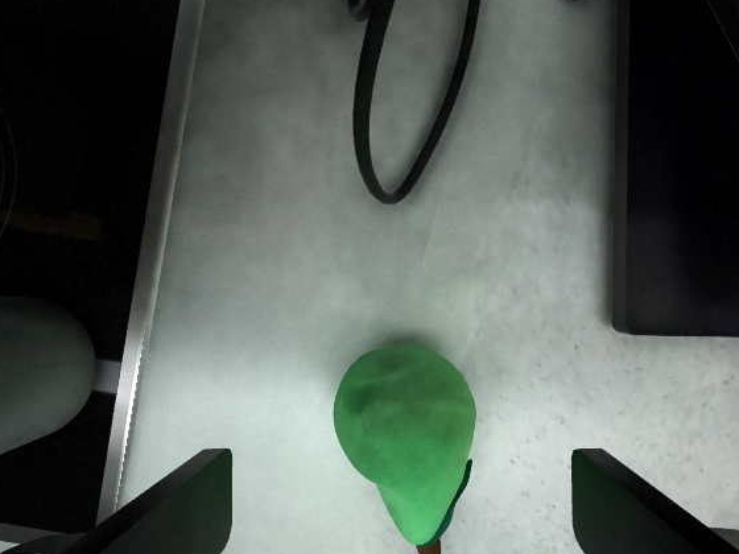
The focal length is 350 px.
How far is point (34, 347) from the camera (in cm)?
15.2
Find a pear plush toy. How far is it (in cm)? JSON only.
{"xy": [401, 410], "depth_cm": 12.4}
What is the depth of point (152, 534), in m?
0.056
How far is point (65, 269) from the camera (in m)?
0.184
